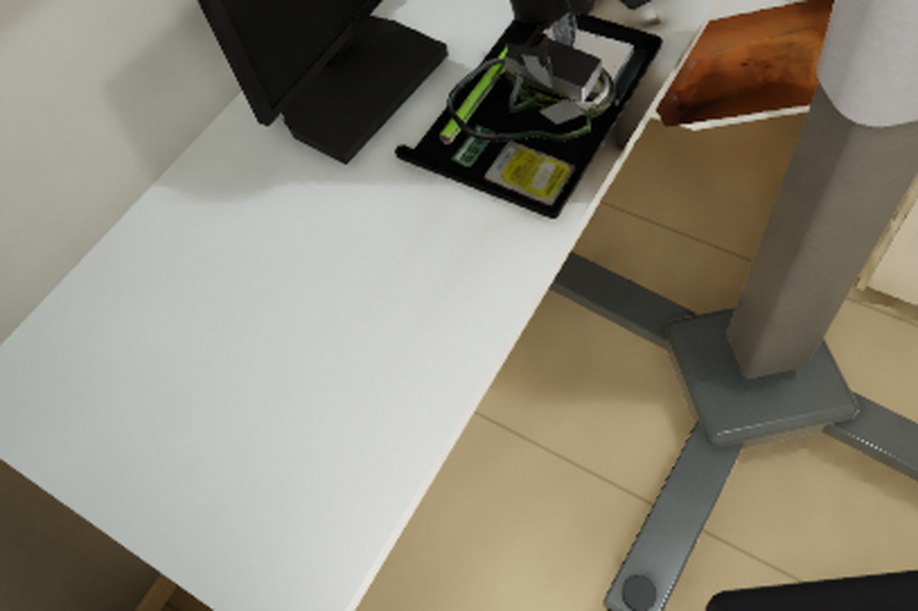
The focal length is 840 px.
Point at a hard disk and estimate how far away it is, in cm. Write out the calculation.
Location: (528, 170)
Edge pixels: (496, 160), (563, 187)
Apparent span = sqrt((563 - 496)^2 + (187 - 160)^2) = 72 px
Actual span ≈ 9.5 cm
Distance = focal length * actual span / apparent span = 840 * 9.5 / 72 = 110.8 cm
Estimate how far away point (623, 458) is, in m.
1.635
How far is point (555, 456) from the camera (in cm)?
165.0
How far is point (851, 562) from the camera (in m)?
1.489
